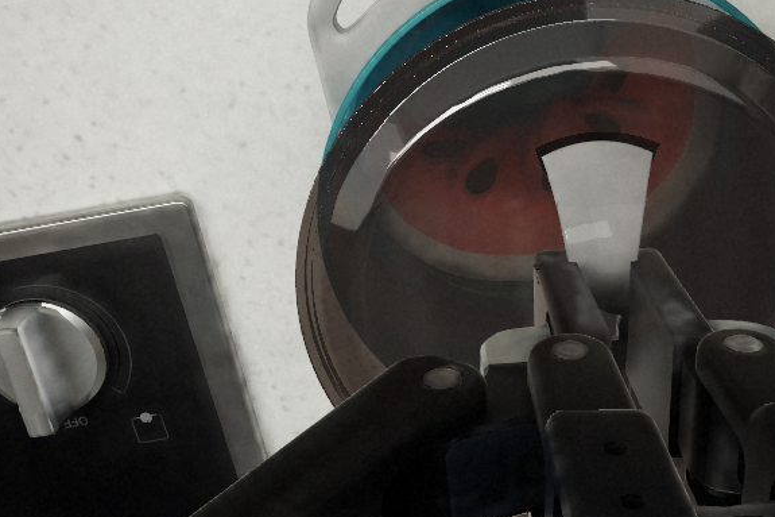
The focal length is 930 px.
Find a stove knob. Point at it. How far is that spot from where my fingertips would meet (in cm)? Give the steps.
Where the fingertips would meet: pixel (592, 298), depth ≈ 17.4 cm
Stove knob: pixel (37, 339), depth ≈ 29.5 cm
Forward = object depth - fingertip depth = 29.5 - 17.4 = 12.1 cm
Right of the fingertips ≈ -15.4 cm
Down from the fingertips ≈ 1.8 cm
Distance = √(forward² + right² + down²) = √(12.1² + (-15.4)² + 1.8²) = 19.7 cm
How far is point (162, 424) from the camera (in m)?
0.322
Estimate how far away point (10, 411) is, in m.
0.319
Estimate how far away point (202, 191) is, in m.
0.294
